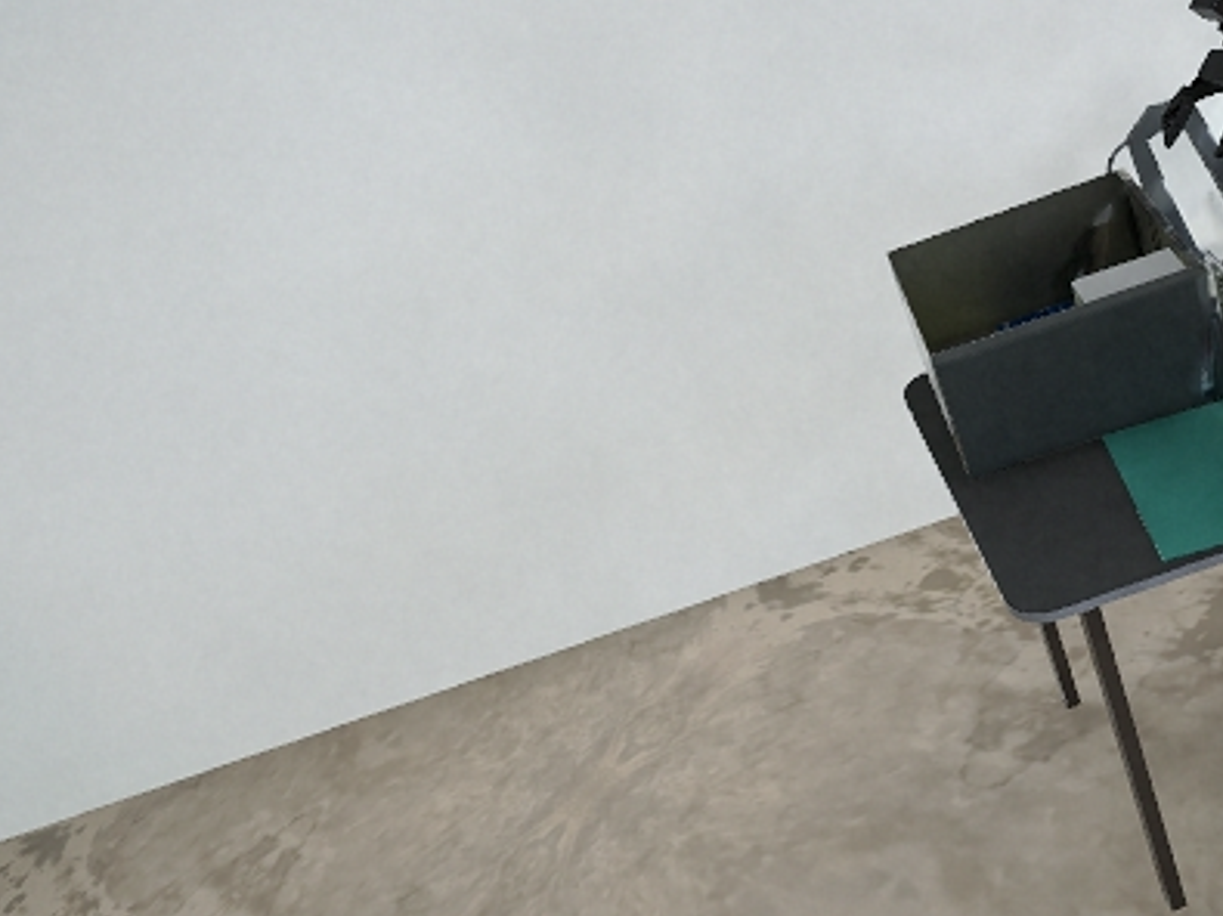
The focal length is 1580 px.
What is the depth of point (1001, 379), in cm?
228.6
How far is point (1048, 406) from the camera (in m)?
2.310
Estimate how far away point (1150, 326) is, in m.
2.244
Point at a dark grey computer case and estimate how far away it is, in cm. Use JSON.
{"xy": [1007, 301], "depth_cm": 267.6}
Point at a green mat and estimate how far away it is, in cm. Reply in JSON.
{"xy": [1193, 493], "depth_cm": 215.3}
